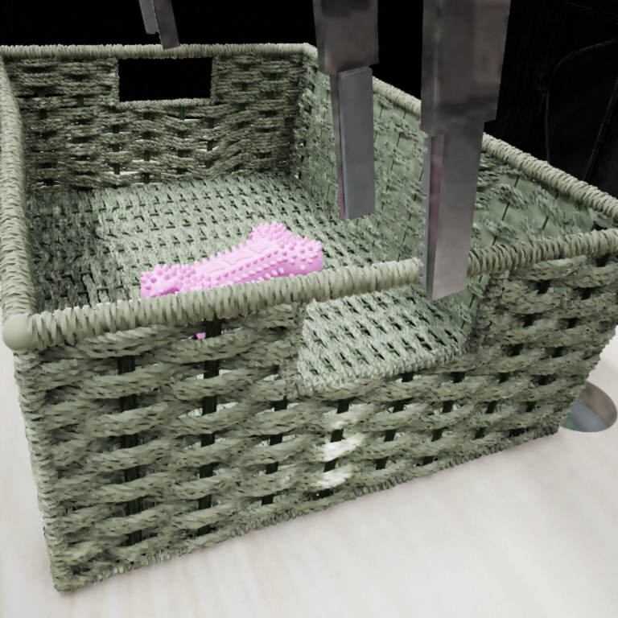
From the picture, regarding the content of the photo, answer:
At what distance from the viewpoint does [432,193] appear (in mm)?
175

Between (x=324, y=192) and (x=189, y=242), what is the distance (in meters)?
0.13

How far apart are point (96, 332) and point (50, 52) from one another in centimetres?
36.8

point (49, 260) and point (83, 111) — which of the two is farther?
point (83, 111)

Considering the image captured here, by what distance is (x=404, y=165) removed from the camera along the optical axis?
429 mm

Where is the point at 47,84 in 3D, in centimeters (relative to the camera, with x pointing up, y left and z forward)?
(17.0, 19.8, 47.6)

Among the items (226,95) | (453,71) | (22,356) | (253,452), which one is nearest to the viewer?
(453,71)

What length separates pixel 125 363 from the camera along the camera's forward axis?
0.636 ft

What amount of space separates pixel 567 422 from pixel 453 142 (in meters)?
1.24

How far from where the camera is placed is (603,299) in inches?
10.65

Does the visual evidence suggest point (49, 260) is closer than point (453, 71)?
No

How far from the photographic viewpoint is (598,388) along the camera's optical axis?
36.5 centimetres

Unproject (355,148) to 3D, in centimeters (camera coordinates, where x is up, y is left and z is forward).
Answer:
(5.7, -1.6, 22.2)

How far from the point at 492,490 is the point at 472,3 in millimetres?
222

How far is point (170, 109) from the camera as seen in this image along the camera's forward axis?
0.53 metres

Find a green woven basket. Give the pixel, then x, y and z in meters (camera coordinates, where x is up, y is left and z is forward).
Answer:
[511, 345], at (-0.016, -0.088, 0.272)

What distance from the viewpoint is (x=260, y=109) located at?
1.819 feet

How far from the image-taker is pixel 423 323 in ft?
1.29
